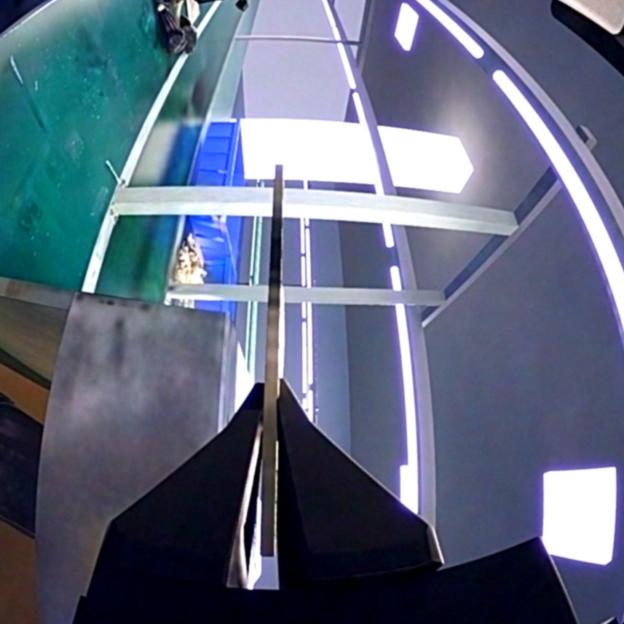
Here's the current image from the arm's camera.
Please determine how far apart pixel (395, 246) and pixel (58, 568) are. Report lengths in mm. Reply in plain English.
1434 mm
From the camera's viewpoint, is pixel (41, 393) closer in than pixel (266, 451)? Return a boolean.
False
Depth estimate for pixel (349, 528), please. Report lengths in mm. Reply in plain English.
The camera is 41 mm from pixel (349, 528).
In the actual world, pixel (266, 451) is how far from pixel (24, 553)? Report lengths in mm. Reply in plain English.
Straight line: 484 mm.
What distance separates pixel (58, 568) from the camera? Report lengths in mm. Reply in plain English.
Roughly 104 mm.
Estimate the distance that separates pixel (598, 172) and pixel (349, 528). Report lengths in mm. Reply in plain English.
My estimate is 657 mm.
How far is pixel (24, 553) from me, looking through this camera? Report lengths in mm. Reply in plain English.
242 mm or so.
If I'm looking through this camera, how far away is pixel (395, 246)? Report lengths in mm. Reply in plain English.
Approximately 1387 mm.
